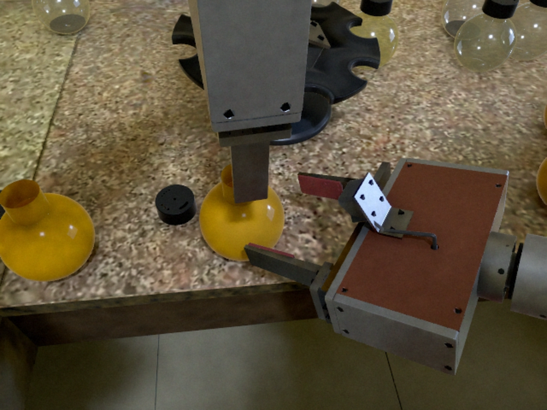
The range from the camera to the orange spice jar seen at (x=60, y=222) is 38 centimeters.
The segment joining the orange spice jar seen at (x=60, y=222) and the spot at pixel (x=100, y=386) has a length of 89 centimeters.
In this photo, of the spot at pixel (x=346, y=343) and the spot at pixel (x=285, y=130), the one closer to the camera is the spot at pixel (x=285, y=130).
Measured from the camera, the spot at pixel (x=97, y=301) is 41 centimeters away.
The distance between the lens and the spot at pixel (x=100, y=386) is 111 centimeters.
